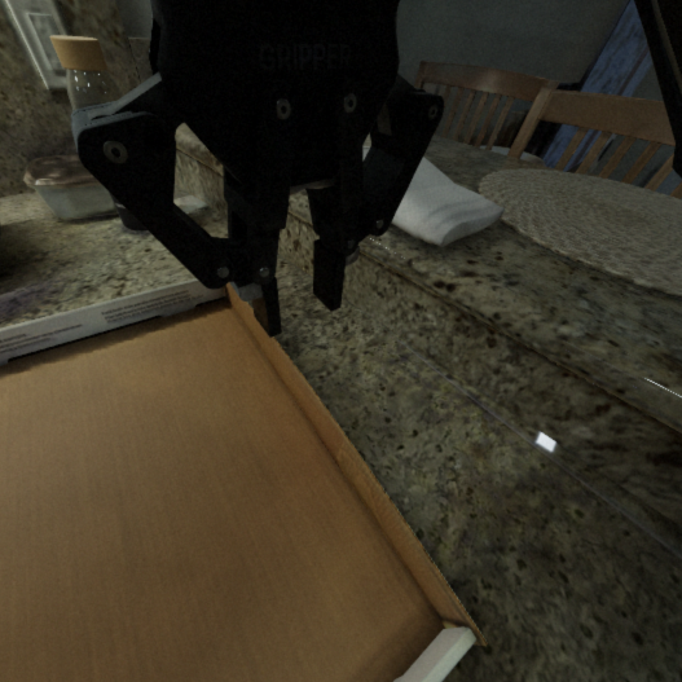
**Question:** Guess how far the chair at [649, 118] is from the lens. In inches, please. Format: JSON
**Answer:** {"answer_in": 25.8}

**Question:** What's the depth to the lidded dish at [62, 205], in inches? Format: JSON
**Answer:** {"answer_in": 18.5}

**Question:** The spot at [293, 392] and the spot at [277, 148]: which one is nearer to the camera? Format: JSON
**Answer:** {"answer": "spot at [277, 148]"}

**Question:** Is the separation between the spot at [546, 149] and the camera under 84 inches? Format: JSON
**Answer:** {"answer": true}

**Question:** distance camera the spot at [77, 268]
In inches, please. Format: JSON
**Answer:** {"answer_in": 15.9}

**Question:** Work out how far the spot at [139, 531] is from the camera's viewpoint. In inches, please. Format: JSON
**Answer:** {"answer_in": 8.0}

